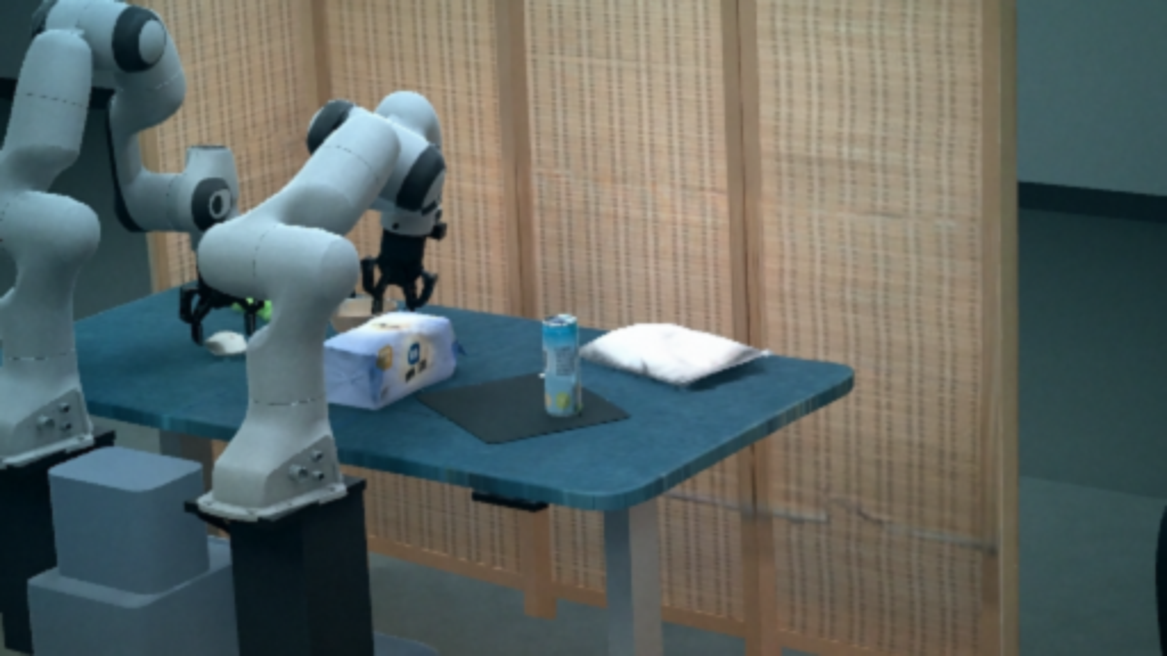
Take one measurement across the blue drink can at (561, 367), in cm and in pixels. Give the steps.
Actual size ≈ 15.8 cm
Edges: (559, 314), (564, 416)
Size in the image = √((564 − 559)² + (416 − 314)²) = 102 px
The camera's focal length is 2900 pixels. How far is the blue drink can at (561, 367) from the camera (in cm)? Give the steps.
Depth = focal length × actual size ÷ size in the image = 2900 × 15.8 ÷ 102 = 449.2 cm
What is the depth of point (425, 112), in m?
4.403
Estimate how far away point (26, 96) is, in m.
4.349
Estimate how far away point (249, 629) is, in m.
4.226
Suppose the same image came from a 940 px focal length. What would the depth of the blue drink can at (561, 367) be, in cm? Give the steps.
Depth = focal length × actual size ÷ size in the image = 940 × 15.8 ÷ 102 = 145.6 cm
